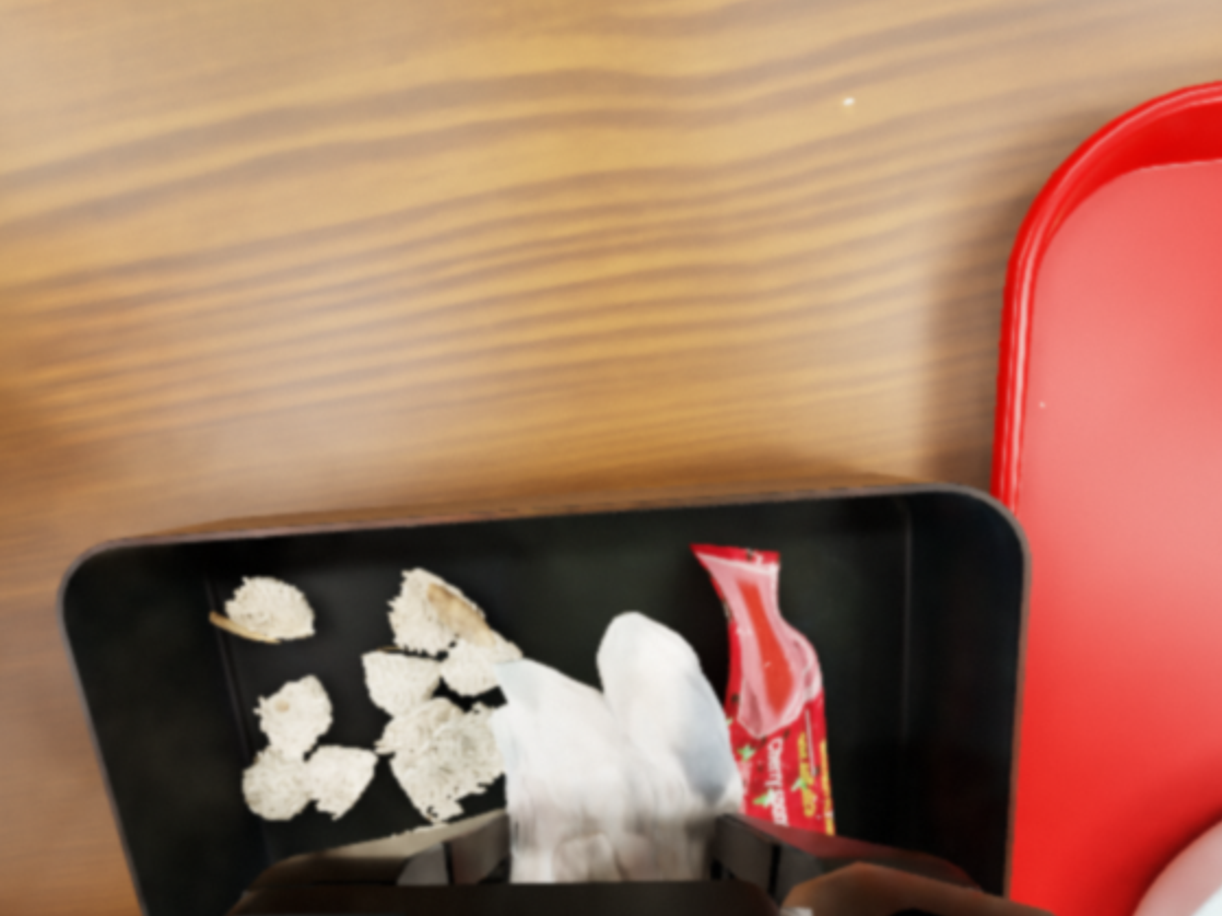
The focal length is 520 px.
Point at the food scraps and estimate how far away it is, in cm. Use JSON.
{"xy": [407, 733], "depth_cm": 17.9}
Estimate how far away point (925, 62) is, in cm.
15.4
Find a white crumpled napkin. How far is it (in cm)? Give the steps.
Pixel: (578, 781)
Opposite edges: (505, 768), (730, 737)
Apparent size = sqrt((730 - 505)^2 + (768 - 737)^2) = 227 px
Physical size: about 5.5 cm
Distance from the camera = focal length * physical size / apparent size = 520 * 5.5 / 227 = 12.6 cm
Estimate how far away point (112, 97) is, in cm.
16.4
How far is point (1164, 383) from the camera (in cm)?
16.4
